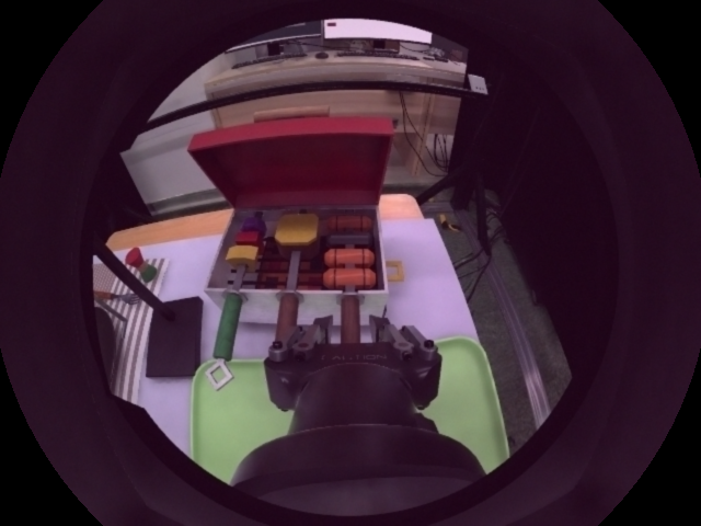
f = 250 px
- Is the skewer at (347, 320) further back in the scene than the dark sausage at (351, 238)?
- no
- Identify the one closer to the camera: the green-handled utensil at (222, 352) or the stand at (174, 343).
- the green-handled utensil
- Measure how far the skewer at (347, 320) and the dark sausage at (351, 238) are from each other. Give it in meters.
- 0.100 m
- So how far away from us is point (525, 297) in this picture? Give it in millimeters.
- 1029 mm
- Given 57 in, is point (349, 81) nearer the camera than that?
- yes
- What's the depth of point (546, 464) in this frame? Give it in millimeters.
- 8 mm
